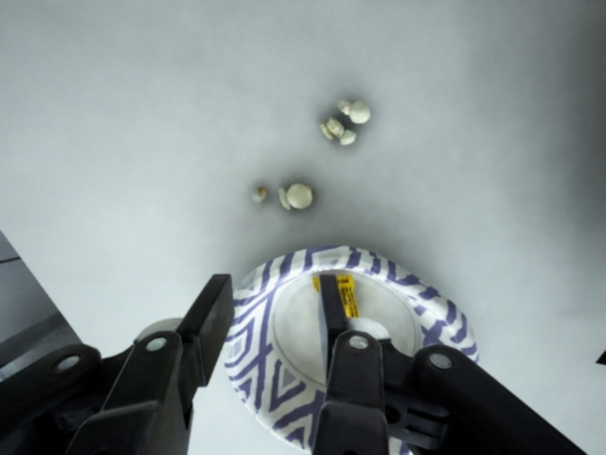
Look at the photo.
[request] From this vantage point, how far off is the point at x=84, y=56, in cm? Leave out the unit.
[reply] 17.5
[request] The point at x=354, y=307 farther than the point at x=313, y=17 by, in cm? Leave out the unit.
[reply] 2.8
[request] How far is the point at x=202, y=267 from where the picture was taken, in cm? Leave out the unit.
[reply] 20.4
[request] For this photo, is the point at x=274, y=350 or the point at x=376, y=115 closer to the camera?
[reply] point at x=376, y=115
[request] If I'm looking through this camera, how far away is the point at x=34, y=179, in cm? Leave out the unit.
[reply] 21.2
